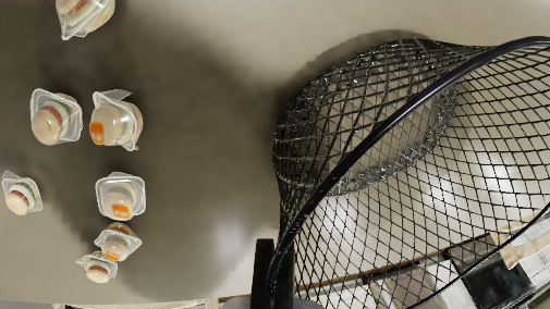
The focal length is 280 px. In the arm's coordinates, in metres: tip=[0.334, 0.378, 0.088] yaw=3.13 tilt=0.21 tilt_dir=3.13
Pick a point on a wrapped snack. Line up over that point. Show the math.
Wrapped snack: pixel (52, 118)
Spot straight below the gripper: (256, 140)
Error right in the image ≈ -0.119 m
Error up in the image ≈ 0.057 m
Image right, in the arm's axes = (cos(yaw), sin(yaw)) = (cos(3.13), sin(3.13)) = (-1.000, 0.012)
Image up, in the arm's axes = (-sin(yaw), cos(yaw)) = (-0.012, -1.000)
Move = error right · image right + error up · image up = -0.119 · (-1.000, 0.012) + 0.057 · (-0.012, -1.000) = (0.118, -0.058) m
Target = tip + move = (0.334, 0.378) + (0.118, -0.058) = (0.452, 0.320) m
Distance to move = √(0.118² + (-0.058)²) = 0.131 m
Lined up before the move (within 0.02 m)? 0.131 ≥ 0.02, so no
